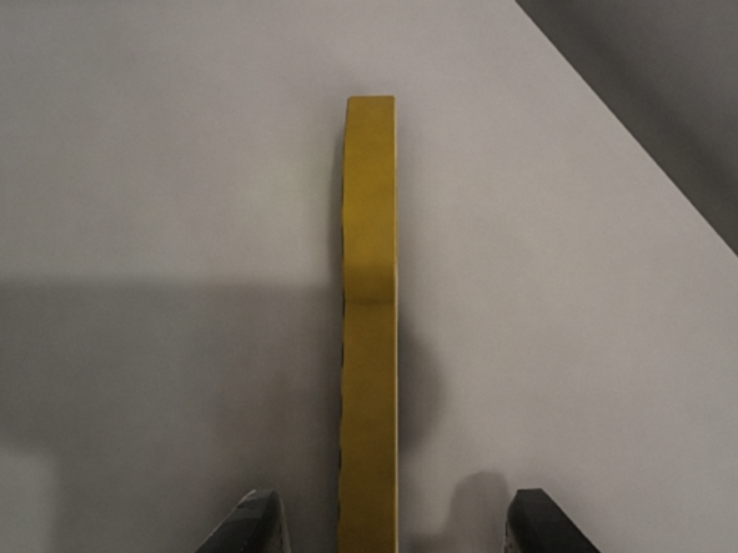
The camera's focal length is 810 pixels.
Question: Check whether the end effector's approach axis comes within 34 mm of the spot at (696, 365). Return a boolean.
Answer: false

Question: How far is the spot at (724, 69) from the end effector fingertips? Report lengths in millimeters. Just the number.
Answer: 145

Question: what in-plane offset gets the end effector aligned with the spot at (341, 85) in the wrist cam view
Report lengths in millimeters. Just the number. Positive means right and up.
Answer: (-13, +60)

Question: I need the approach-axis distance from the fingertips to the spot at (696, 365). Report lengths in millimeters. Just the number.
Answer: 33

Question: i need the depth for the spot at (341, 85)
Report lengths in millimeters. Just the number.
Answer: 165

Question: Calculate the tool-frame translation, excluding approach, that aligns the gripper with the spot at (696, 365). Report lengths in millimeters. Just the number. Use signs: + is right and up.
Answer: (+51, +16)

